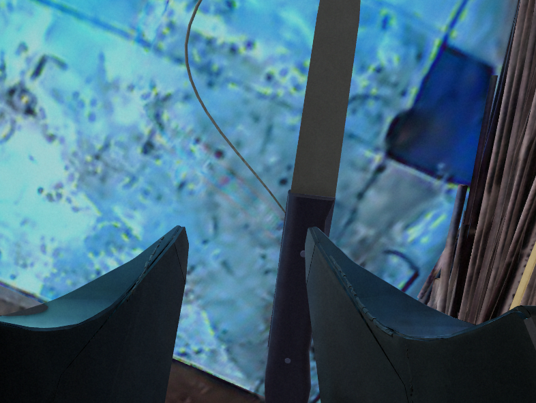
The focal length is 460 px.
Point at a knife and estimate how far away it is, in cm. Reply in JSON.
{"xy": [333, 17], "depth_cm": 17.4}
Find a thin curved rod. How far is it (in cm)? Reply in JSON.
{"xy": [186, 40], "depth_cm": 18.7}
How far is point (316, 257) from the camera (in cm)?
12.6
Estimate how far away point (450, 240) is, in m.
0.197
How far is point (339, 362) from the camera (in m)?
0.100
